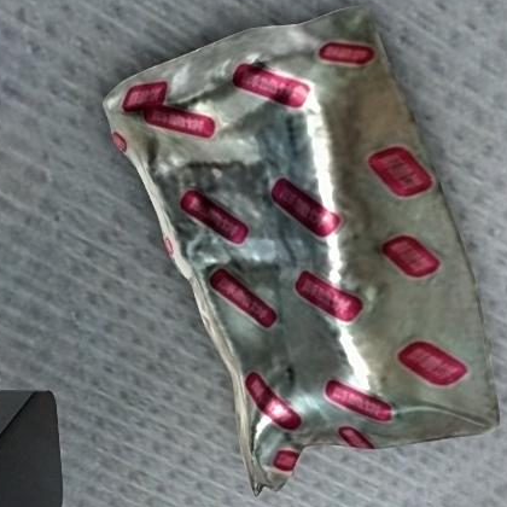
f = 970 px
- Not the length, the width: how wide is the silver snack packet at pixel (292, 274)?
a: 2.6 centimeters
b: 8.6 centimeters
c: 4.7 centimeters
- b: 8.6 centimeters
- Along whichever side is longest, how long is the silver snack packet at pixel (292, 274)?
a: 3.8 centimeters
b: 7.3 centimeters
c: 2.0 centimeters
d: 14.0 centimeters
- d: 14.0 centimeters
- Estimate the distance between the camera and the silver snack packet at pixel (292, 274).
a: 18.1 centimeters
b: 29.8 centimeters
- b: 29.8 centimeters
